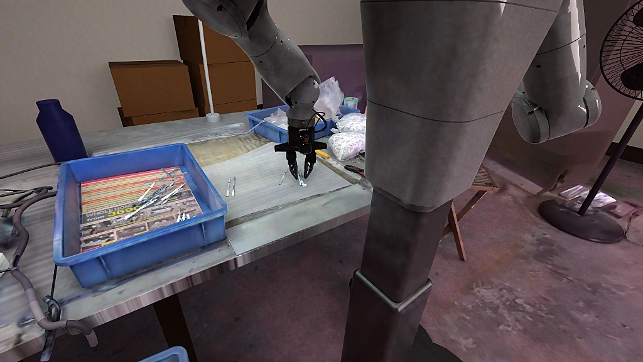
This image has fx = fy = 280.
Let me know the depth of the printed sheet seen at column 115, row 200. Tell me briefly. Maybe 28.2 inches.
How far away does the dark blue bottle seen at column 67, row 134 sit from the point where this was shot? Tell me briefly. Looks like 33.3 inches.
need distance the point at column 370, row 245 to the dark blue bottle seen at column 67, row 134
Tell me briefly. Best guess: 37.1 inches.
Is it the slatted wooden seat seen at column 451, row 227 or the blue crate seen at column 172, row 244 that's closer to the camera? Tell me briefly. Looks like the blue crate.
